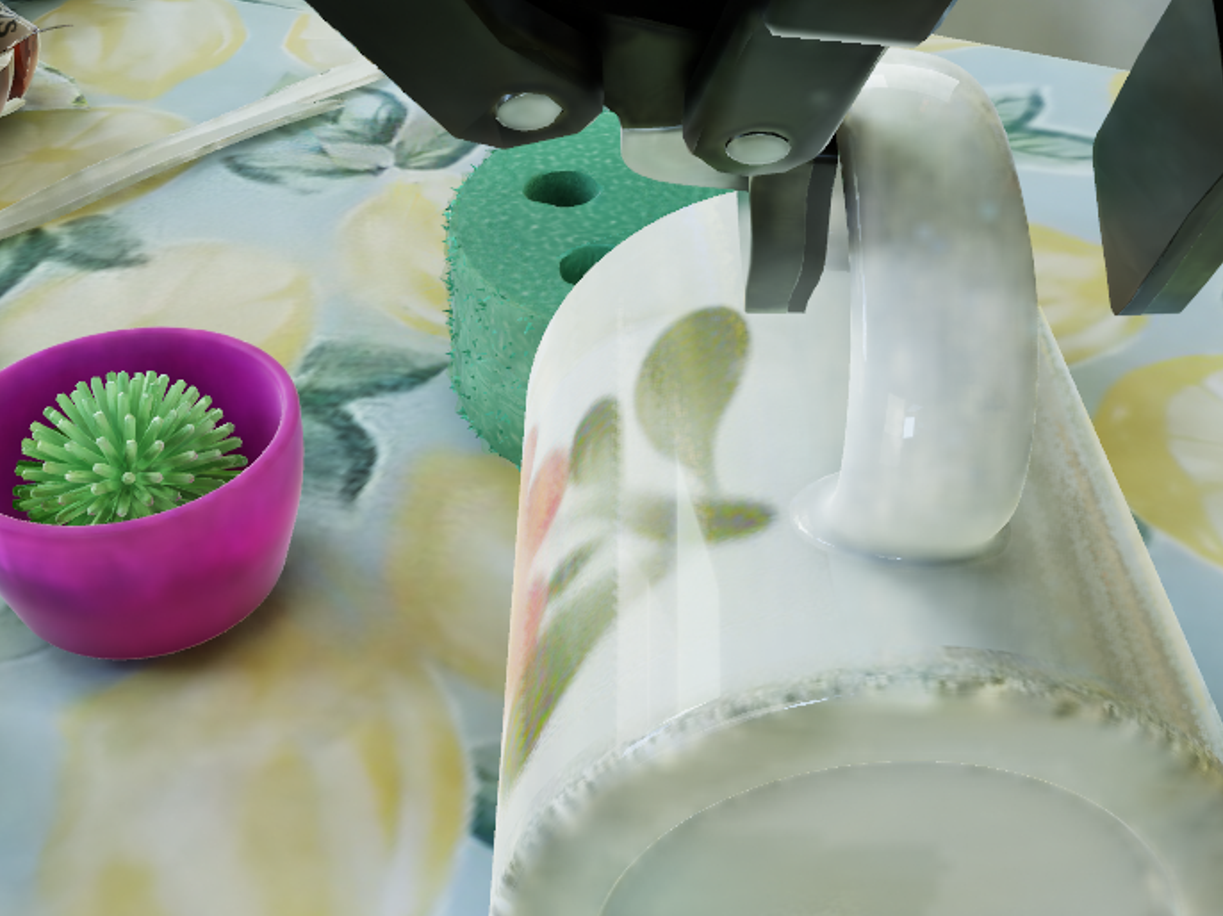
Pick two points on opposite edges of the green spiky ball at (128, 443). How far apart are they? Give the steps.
Actual size ~ 3.3 cm
Endpoints: (23, 475), (220, 417)
Size in pixels = sqrt((220 - 23)**2 + (475 - 417)**2) = 205 px
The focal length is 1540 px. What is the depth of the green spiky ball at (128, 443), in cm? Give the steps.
Depth = focal length * actual size / size in pixels = 1540 * 3.3 / 205 = 24.8 cm
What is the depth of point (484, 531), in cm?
28.6
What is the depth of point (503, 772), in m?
0.172
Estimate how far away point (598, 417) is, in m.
0.195
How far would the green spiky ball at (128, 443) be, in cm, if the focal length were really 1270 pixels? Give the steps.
Depth = focal length * actual size / size in pixels = 1270 * 3.3 / 205 = 20.4 cm
